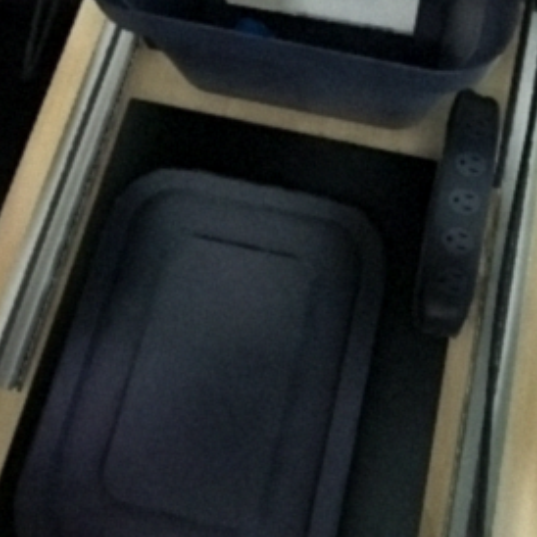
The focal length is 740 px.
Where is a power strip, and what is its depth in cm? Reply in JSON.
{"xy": [465, 153], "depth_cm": 73.9}
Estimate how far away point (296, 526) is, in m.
0.66
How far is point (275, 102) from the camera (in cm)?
81.4
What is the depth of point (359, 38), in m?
0.87
